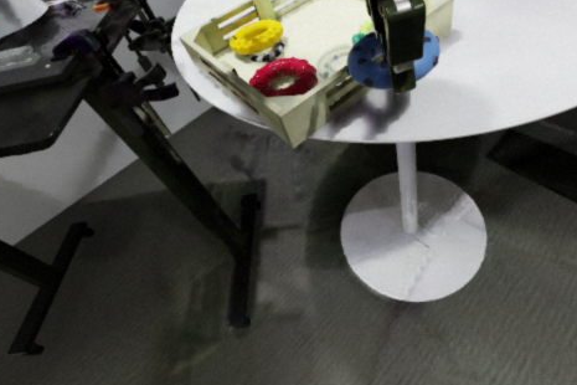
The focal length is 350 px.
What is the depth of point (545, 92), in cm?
40.5
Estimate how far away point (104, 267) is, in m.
1.602
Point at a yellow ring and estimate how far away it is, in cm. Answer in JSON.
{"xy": [272, 34], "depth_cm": 53.3}
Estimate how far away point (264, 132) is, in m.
2.013
